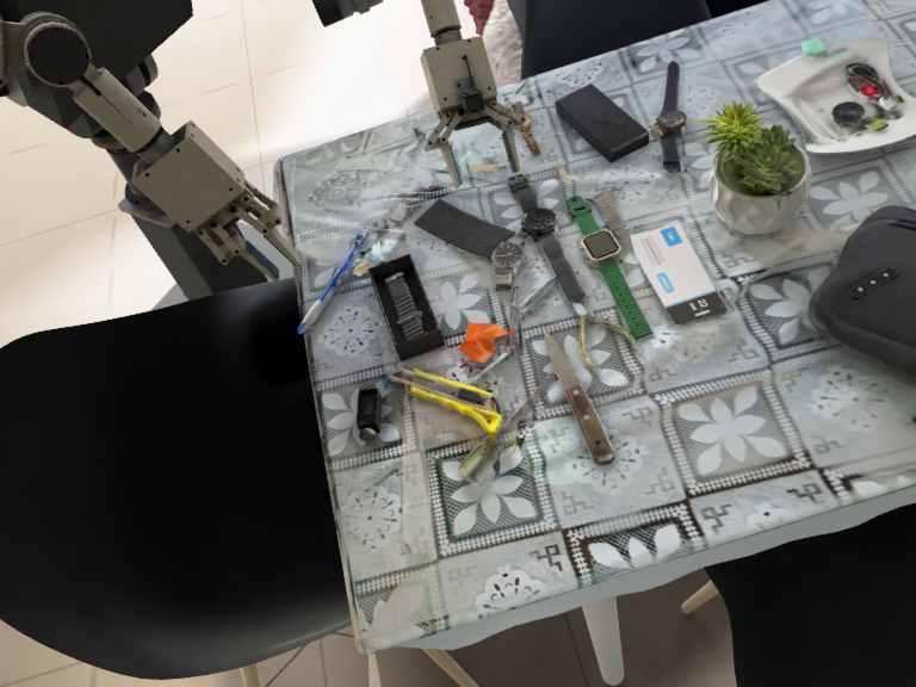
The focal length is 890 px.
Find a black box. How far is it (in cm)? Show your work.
Location: (618, 130)
Edge pixels: (585, 140), (617, 105)
Size in the image = √((617 − 585)² + (140 − 105)²) = 47 px
True size ≈ 7.3 cm
Depth = focal length × true size ÷ size in the image = 890 × 7.3 ÷ 47 = 138.2 cm
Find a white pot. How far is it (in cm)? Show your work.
Location: (747, 192)
Edge pixels: (744, 106), (771, 232)
Size in the image = √((771 − 744)² + (232 − 106)²) = 129 px
True size ≈ 15.9 cm
Depth = focal length × true size ÷ size in the image = 890 × 15.9 ÷ 129 = 109.7 cm
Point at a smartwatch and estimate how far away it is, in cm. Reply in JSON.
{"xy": [596, 241], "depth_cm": 117.1}
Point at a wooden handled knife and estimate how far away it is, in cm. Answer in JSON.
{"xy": [604, 457], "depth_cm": 97.2}
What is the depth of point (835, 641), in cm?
116.3
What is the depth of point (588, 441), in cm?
98.7
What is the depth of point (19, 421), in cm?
124.5
